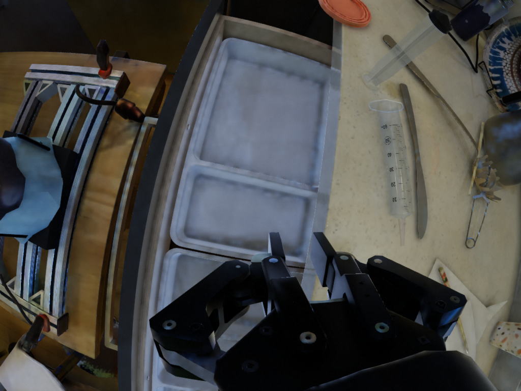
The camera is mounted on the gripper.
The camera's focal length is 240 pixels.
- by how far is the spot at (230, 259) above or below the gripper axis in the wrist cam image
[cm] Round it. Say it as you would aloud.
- Ten centimetres down
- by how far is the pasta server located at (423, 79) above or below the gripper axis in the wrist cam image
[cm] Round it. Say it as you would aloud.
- Eighteen centimetres up
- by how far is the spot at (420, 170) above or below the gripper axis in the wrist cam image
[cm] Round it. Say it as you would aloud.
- Four centimetres up
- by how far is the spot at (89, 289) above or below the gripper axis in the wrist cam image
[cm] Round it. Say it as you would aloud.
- Seventeen centimetres down
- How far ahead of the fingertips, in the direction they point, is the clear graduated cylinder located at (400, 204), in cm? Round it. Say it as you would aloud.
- Eight centimetres
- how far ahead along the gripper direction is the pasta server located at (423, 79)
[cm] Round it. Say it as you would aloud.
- Eighteen centimetres
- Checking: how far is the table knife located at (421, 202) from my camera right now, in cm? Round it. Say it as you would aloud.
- Twenty-eight centimetres
